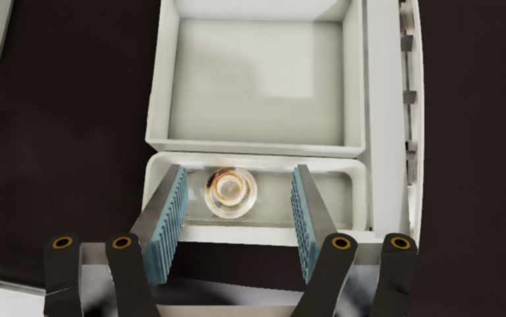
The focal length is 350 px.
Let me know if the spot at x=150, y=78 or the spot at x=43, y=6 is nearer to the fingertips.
The spot at x=150, y=78
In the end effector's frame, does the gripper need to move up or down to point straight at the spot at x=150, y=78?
Up
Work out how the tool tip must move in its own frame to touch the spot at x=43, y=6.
14.0 centimeters to the left; 8.1 centimeters up; 10.4 centimeters forward
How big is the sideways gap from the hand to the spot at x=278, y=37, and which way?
2.5 centimeters to the right
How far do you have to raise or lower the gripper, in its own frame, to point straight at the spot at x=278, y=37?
6.2 centimeters up
